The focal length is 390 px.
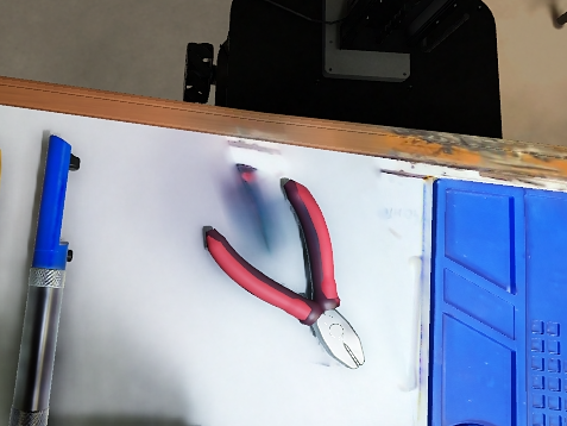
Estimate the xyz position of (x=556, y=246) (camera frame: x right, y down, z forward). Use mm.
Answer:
(144, 21, 290)

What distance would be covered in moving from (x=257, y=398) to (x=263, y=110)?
0.68 m

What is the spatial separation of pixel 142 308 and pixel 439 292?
0.17 meters

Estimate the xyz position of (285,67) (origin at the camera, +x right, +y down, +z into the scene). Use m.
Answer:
(-0.018, -0.296, 0.856)

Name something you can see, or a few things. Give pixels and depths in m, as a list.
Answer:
- red pliers [310,309]: 0.224 m

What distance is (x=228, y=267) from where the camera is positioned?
0.21 m

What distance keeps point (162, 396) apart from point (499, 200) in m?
0.23

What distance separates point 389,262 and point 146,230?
143mm

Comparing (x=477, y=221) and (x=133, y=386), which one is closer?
(x=133, y=386)

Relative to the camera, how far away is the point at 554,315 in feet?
0.92

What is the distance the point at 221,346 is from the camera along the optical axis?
216 mm

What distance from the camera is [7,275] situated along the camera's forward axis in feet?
0.60

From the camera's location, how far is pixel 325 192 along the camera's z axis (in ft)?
0.83

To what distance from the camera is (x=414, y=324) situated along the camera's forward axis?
25.6 cm

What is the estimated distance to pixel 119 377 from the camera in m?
0.19

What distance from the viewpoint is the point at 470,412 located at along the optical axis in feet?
0.84

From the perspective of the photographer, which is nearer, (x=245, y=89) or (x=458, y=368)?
(x=458, y=368)

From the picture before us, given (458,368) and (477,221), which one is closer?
(458,368)
